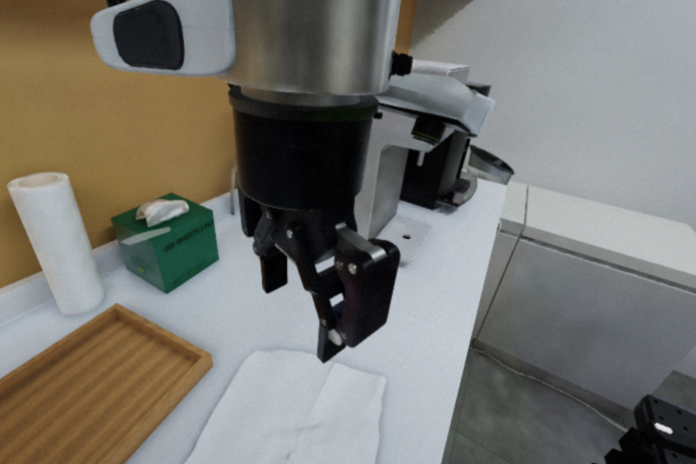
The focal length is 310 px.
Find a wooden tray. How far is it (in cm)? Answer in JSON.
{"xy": [166, 403], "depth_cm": 35.7}
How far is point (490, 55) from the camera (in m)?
1.392
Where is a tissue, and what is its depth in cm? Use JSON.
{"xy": [151, 209], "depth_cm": 49.9}
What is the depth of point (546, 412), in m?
1.258
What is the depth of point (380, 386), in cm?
40.7
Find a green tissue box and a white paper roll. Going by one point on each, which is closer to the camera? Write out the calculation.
Green tissue box: at (181, 255), depth: about 53.3 cm
White paper roll: at (78, 269), depth: about 45.3 cm
Compare the depths: 45.3 < 53.3
Closer to the camera: white paper roll
